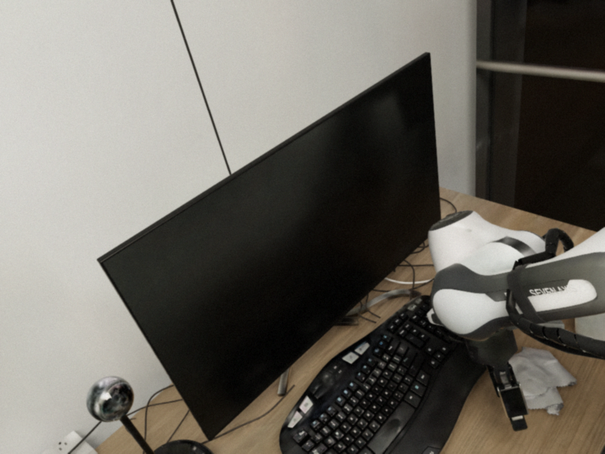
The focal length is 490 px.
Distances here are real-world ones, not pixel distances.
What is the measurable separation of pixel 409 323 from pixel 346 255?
0.207 metres

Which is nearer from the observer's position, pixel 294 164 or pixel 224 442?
pixel 294 164

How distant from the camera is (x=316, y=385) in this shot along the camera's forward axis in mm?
945

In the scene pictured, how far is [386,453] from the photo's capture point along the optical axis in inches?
33.18

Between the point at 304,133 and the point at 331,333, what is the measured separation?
0.515 meters

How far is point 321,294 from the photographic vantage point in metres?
0.949

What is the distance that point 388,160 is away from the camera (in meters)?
0.964

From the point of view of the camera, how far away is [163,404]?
105.8cm

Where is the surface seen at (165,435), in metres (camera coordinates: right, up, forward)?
(-0.277, -0.422, 0.995)

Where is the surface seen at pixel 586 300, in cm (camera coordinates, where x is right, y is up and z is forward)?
(27.7, -7.2, 48.0)

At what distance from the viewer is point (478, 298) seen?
0.577 meters

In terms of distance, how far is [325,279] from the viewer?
94.5cm

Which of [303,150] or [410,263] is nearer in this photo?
[303,150]

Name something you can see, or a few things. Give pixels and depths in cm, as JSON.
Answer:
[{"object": "black monitor", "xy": [377, 162], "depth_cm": 94.1}]

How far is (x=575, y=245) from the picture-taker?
1.181 meters

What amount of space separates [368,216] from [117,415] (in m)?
0.563

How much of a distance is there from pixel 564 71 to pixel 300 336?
1.226 m

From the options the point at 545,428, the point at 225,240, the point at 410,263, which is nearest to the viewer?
the point at 225,240
